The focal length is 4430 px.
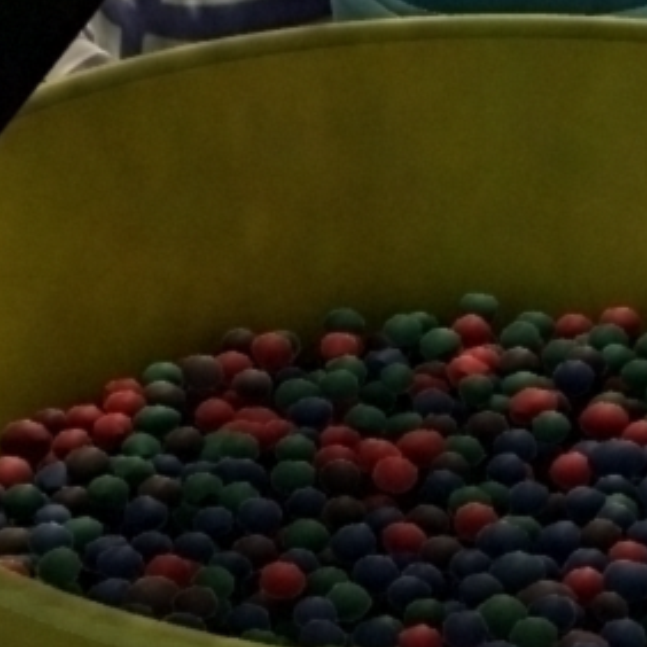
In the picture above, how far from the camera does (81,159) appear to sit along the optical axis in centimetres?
56.4

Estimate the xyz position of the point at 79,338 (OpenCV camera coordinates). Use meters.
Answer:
(-0.031, 0.002, 0.562)

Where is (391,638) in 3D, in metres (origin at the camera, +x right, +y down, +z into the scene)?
(0.008, 0.036, 0.501)

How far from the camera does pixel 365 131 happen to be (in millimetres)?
581

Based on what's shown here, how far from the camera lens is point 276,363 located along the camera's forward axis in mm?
568

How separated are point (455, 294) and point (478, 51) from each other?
3.2cm

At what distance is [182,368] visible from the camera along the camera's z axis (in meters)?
0.56

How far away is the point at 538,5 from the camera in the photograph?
70.9 cm

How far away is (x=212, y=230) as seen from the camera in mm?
574

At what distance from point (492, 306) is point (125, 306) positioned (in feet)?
0.16

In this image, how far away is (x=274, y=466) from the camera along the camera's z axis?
1.814 ft

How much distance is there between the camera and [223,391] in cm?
57.4

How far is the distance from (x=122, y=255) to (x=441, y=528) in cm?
6.5

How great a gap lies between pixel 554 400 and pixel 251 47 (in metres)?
0.06

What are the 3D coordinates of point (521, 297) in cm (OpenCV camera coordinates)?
(2.6, -0.3, 58.4)

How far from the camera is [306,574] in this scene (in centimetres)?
51.8

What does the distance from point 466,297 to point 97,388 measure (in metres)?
0.05

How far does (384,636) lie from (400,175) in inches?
3.86
